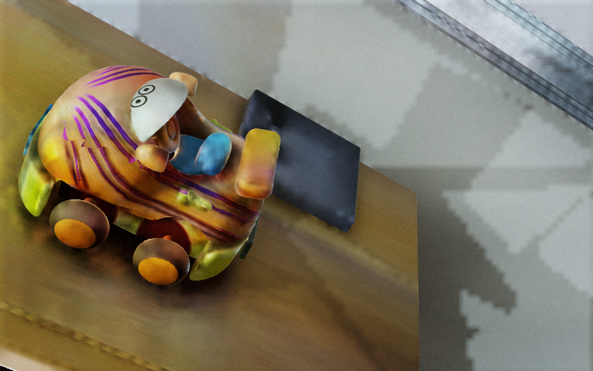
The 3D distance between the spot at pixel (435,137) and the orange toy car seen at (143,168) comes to 29.3cm.
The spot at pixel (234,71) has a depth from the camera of 54.5cm.
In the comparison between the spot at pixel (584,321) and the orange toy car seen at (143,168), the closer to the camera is the orange toy car seen at (143,168).
